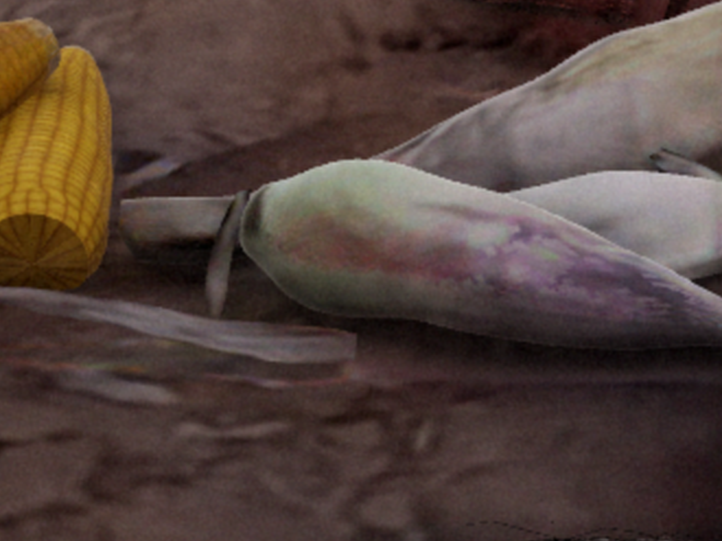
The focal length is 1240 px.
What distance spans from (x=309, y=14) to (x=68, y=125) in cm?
19.0

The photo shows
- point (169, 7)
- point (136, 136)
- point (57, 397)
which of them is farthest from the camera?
point (169, 7)

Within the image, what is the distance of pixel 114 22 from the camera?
23.17 inches

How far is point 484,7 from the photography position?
21.91 inches

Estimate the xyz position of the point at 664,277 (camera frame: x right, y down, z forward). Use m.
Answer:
(0.073, 0.002, 0.303)

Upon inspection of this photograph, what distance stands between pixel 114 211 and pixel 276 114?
9.8 centimetres

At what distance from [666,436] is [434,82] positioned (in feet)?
0.911

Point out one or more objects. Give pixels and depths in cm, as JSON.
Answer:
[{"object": "green purple ear", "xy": [320, 220], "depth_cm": 33.6}]

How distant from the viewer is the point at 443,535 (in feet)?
0.876

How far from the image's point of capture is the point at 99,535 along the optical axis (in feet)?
0.878

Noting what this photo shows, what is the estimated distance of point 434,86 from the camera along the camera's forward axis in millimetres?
528

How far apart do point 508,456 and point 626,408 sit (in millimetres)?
31

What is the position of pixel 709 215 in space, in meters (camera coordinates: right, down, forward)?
(0.096, -0.015, 0.347)

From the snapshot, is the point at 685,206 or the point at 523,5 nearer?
the point at 685,206

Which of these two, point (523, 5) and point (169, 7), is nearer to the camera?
point (523, 5)

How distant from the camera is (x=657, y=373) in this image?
30.4 centimetres

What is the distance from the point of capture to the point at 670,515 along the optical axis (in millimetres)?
262

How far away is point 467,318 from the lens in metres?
0.325
